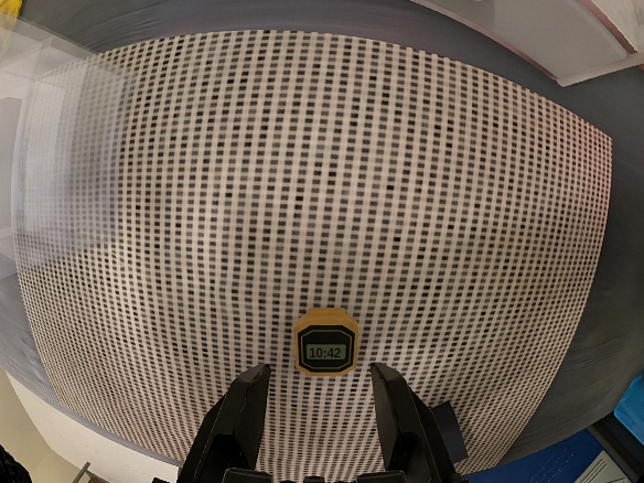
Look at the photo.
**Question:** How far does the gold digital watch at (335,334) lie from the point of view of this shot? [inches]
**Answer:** 4.9

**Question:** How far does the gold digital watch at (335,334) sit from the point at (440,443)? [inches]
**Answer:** 2.8

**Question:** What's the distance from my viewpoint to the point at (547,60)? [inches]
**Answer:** 3.4

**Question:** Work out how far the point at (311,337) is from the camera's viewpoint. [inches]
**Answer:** 5.0

